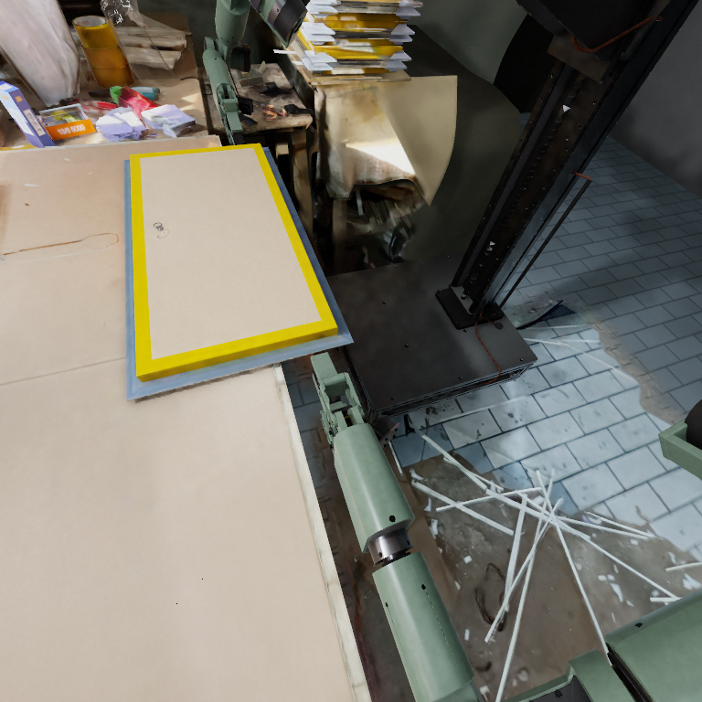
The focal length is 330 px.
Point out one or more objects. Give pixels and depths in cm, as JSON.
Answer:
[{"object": "rectangular panel", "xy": [249, 258], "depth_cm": 49.5}, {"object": "tan sheet", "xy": [377, 113], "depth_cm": 98.7}, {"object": "white strips", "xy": [530, 556], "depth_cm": 105.8}]

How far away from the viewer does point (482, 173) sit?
134.9cm

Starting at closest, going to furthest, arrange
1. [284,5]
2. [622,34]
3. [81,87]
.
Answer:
[622,34], [284,5], [81,87]

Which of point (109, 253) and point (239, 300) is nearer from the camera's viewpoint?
point (239, 300)

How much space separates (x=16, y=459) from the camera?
0.344m

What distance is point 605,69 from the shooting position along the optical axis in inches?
21.13

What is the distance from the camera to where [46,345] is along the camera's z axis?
1.371ft

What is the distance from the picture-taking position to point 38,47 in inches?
29.44

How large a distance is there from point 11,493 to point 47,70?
988 millimetres

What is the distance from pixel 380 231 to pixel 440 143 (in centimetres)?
40.1

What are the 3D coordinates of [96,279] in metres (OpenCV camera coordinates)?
(-0.373, -0.105, 0.483)

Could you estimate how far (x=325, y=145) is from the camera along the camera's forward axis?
1.018 meters

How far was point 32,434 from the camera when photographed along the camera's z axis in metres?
0.359

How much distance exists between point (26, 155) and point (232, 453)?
0.744 metres

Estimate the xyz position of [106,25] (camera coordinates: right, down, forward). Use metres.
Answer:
(-0.602, -0.802, 0.812)

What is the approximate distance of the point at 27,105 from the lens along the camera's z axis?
65.9cm

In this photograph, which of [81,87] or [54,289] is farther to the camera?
[81,87]

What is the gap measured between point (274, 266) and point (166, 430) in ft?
0.863
